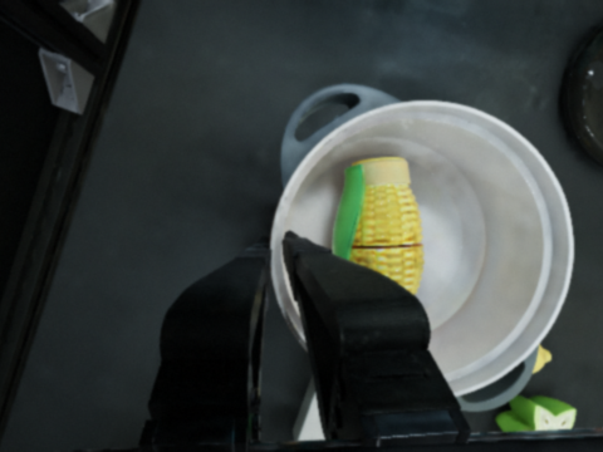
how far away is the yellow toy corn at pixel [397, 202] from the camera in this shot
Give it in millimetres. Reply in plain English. Estimated at 153 millimetres.
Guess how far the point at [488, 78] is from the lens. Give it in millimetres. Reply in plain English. Maybe 259 millimetres.
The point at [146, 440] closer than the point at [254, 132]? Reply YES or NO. YES.
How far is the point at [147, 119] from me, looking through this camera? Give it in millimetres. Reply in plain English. The point at [147, 119] sits about 234 millimetres away.
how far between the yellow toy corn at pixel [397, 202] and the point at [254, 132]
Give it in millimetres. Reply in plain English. 132 millimetres or so.
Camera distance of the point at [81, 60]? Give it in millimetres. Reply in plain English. Close to 187 millimetres.
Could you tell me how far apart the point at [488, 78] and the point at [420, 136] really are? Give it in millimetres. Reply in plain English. ~139 millimetres
